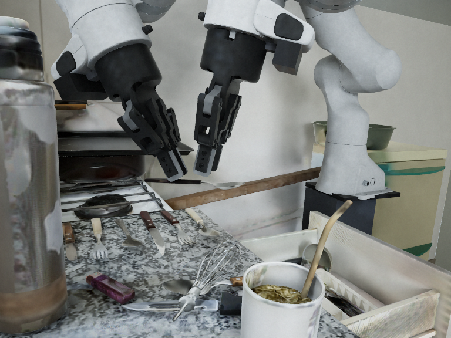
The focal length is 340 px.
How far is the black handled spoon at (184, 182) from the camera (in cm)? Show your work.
Real size ≈ 13.0 cm
Opposite edges: (144, 180), (238, 186)
Size in the image = √((238 - 144)² + (186 - 180)²) = 94 px
Depth = focal length · real size / size in the image = 340 · 13.0 / 94 = 47.0 cm
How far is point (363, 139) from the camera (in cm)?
91.4
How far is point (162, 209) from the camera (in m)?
0.780
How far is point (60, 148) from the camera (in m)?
0.938
